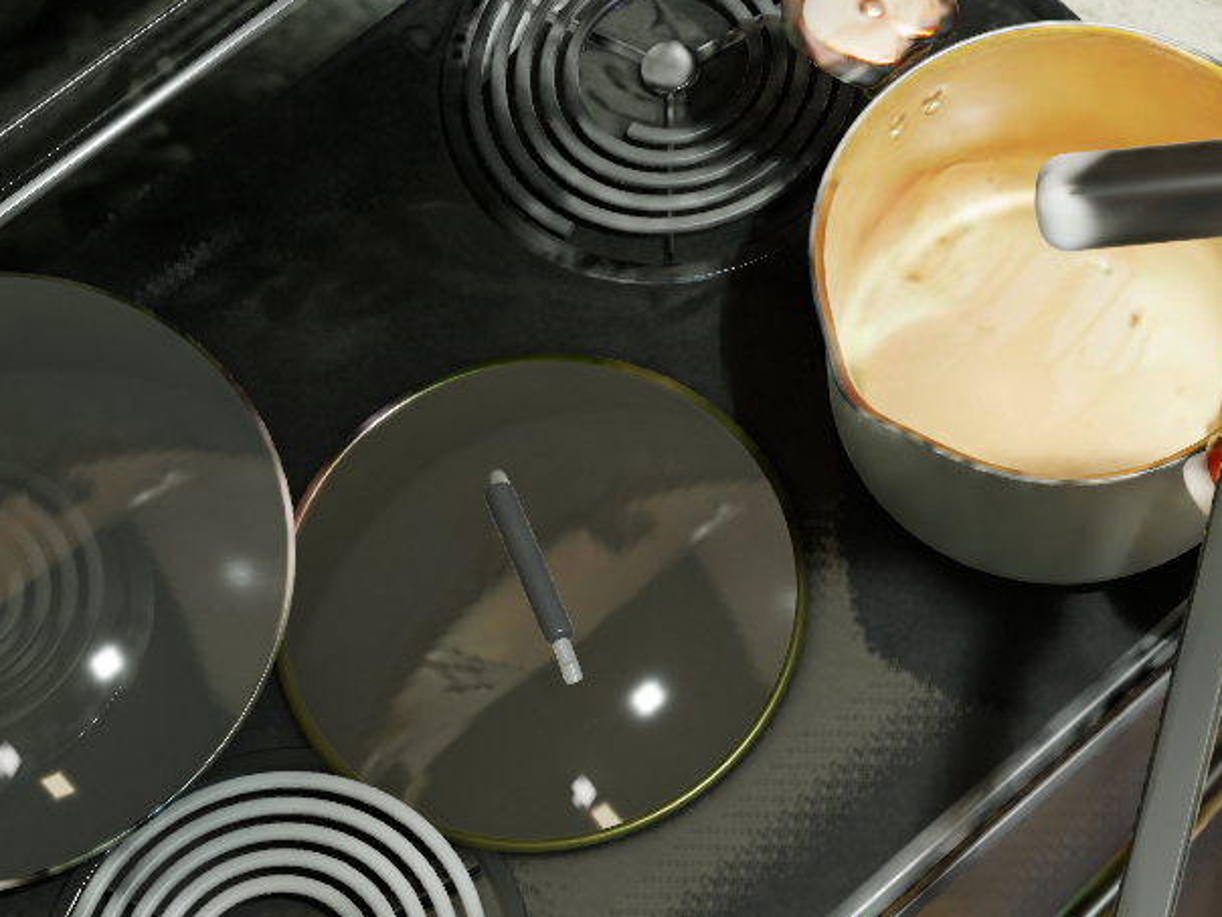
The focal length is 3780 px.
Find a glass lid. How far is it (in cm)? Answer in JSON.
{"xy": [577, 600], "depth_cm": 172.2}
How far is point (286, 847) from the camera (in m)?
1.710
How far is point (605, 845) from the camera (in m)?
1.710
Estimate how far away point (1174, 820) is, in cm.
130.1
